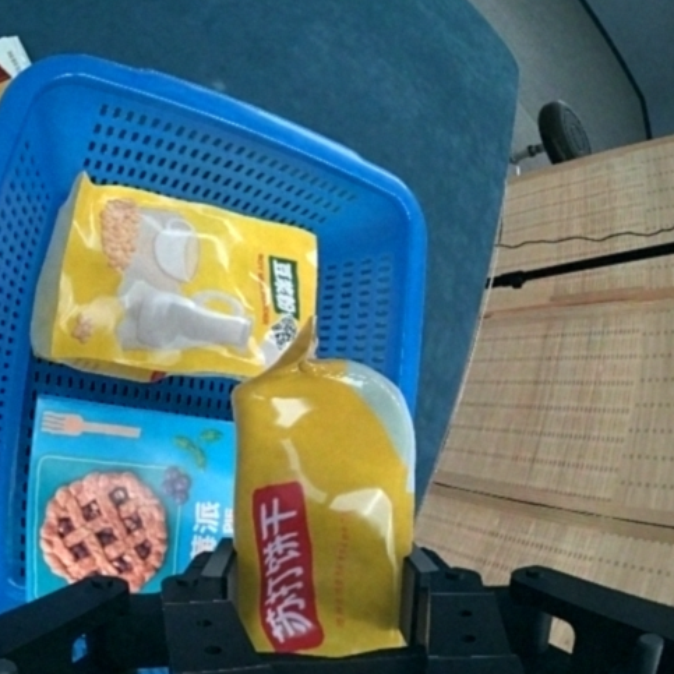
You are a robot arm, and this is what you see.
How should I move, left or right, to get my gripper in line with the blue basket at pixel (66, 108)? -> Left, that's it.
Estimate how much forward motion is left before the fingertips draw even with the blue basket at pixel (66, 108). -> Roughly 4.9 centimetres.
